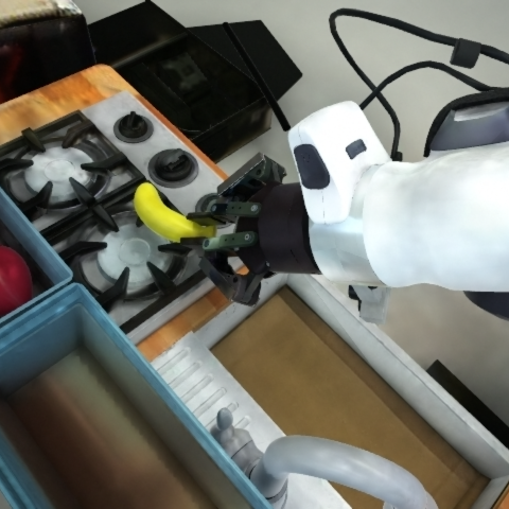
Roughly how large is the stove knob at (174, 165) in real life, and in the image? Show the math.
Real span ≈ 4.2 cm
Endpoints: (157, 174), (189, 158)
Span in the image = sqrt((189 - 157)^2 + (174 - 158)^2) = 36 px
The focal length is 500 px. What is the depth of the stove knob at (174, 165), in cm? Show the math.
Distance = focal length * real span / span in the image = 500 * 4.2 / 36 = 58.3 cm
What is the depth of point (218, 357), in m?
0.59
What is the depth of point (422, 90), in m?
1.65
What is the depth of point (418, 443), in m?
0.57
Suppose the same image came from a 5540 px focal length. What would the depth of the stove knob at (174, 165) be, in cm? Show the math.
Distance = focal length * real span / span in the image = 5540 * 4.2 / 36 = 646.3 cm
